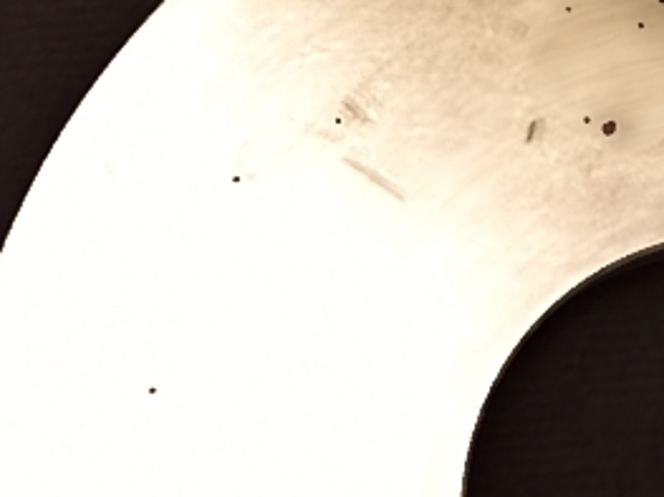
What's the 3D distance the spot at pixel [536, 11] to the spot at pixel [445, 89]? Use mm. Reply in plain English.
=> Somewhere around 11 millimetres.
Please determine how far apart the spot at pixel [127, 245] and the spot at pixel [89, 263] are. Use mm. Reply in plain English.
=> It's about 4 millimetres.
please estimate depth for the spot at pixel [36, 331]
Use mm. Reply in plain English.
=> Around 163 millimetres.
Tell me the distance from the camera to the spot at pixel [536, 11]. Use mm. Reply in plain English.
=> Its depth is about 173 millimetres.
